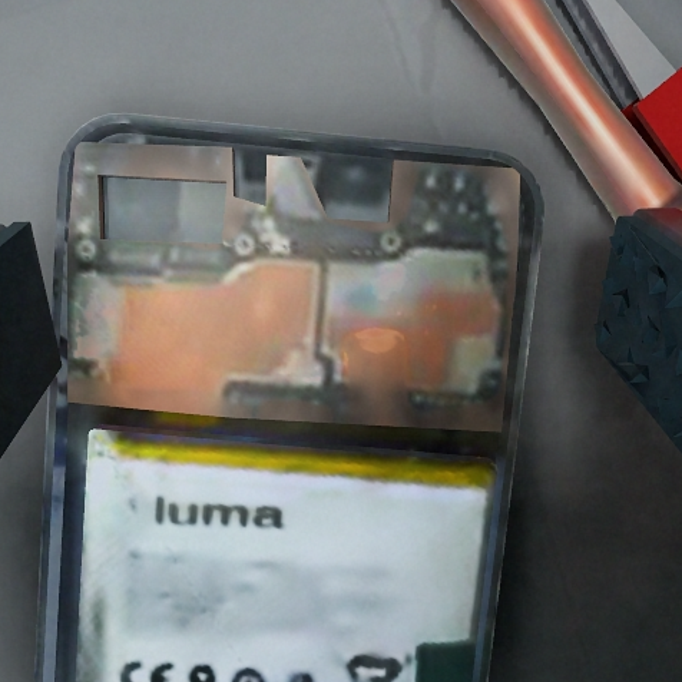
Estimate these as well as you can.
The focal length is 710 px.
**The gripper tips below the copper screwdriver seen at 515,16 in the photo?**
yes

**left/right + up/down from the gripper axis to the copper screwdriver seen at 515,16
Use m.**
0.03 right, 0.03 up

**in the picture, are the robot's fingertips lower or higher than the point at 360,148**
lower

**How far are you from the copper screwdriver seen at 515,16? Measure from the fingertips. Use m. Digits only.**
0.05

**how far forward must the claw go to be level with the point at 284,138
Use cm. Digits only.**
2

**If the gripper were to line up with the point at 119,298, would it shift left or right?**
left

